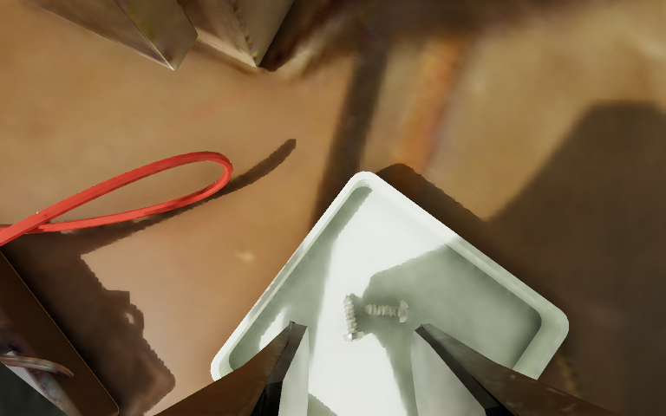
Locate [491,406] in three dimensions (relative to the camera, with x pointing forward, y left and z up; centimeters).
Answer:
(6.4, -2.2, -2.7)

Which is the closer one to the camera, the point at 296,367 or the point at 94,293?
the point at 296,367

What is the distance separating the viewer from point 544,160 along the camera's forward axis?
0.535ft

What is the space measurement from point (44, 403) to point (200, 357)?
0.480 ft

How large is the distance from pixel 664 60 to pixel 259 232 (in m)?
0.158

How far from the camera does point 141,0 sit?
11.0 cm

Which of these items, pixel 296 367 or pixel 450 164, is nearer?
pixel 296 367

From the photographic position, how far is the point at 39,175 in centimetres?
16.3

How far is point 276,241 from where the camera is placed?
16.0 centimetres

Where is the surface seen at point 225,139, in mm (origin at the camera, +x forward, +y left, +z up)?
(165, 38, 24)

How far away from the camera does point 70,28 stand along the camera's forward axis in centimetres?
17.1

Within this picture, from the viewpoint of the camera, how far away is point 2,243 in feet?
0.354

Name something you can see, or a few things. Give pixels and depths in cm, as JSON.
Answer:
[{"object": "small silver screw", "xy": [349, 310], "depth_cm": 14.9}]

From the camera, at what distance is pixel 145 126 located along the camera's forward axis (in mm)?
166

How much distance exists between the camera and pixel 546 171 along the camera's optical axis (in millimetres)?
162

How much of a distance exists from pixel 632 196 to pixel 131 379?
7.13 inches

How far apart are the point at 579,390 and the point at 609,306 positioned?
0.030 m
